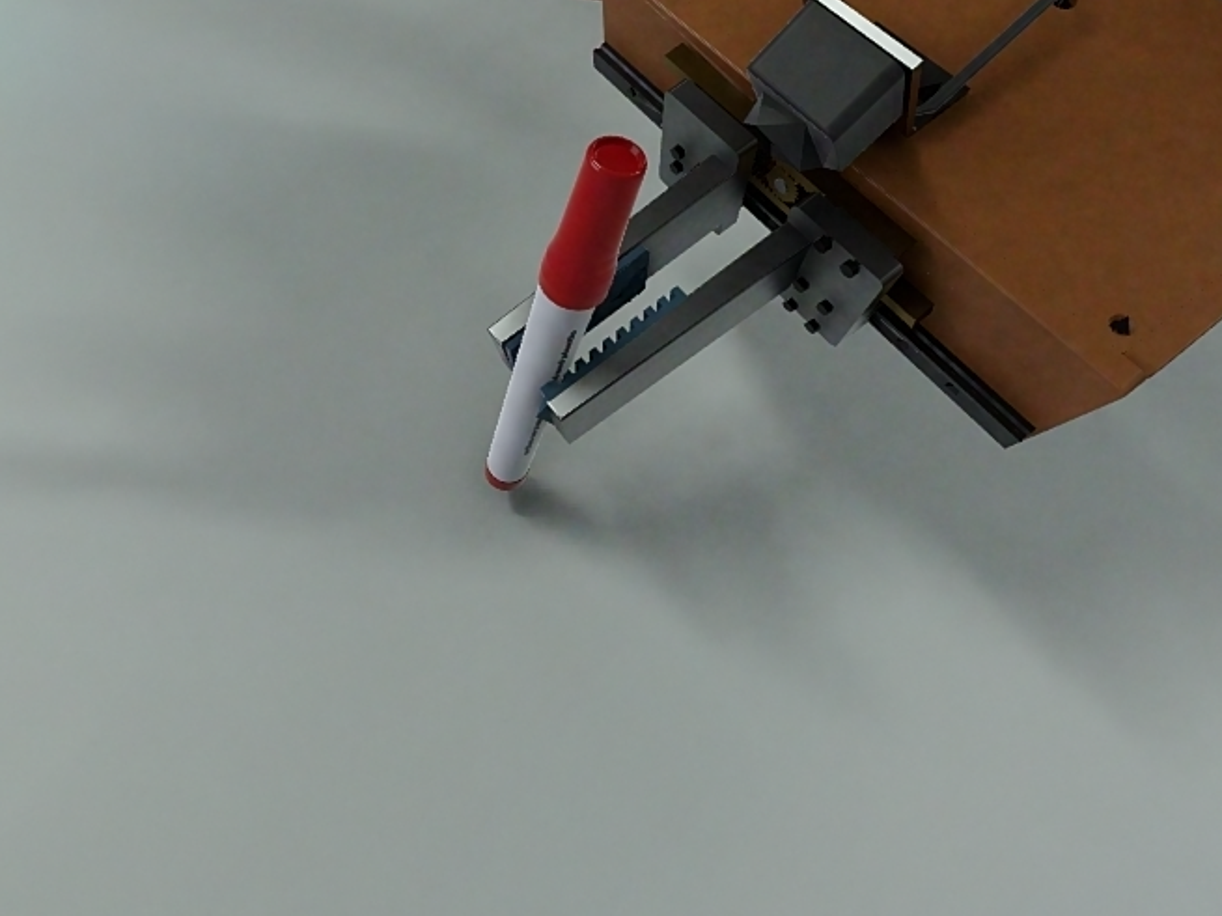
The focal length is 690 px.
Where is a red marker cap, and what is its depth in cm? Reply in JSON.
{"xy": [594, 200], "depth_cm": 11.1}
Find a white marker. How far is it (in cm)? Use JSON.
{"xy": [555, 336], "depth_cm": 14.1}
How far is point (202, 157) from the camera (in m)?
0.283
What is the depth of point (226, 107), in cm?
30.1
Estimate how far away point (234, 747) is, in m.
0.175
